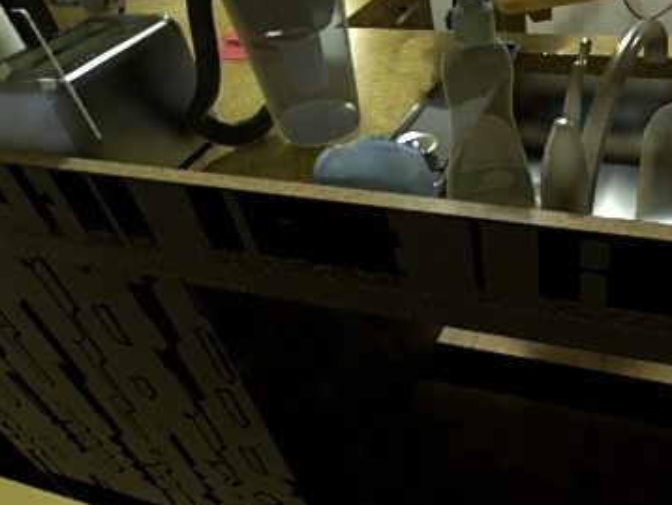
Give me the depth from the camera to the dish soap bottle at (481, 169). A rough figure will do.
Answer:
50 centimeters.
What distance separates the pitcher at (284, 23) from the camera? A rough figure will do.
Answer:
72 centimeters.
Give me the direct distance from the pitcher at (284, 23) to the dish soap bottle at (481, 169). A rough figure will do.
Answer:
34 centimeters.
